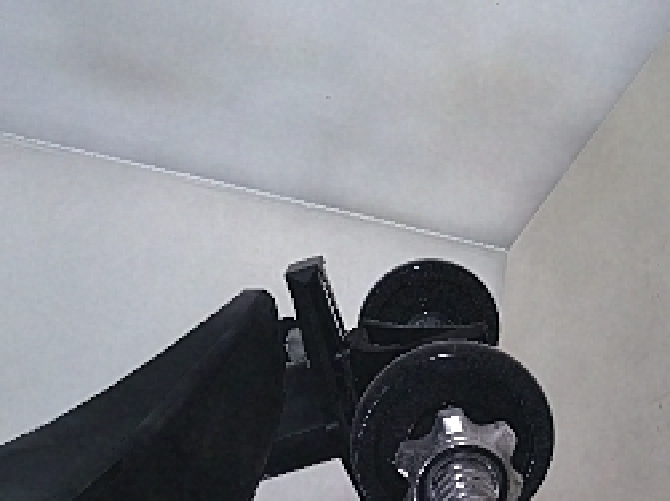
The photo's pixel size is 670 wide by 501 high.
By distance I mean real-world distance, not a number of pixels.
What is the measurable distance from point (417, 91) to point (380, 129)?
9.9 centimetres

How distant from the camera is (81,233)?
1.10m

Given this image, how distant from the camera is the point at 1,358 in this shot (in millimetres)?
1025

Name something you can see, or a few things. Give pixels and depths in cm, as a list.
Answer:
- silver star nut (500,443): 29.4 cm

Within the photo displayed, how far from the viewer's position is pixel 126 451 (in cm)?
8.4

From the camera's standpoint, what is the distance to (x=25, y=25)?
91.8 cm

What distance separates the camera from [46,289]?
1.07 m

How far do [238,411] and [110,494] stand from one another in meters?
0.03

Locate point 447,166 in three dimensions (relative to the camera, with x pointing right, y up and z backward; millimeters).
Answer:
(160, 118, -985)

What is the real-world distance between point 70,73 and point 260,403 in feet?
3.13

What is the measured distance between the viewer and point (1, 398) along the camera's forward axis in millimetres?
1005

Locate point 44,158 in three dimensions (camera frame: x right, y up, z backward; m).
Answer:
(-0.409, 0.139, -1.145)

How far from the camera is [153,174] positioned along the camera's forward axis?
115.2 cm

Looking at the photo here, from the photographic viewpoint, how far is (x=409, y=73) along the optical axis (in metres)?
0.83
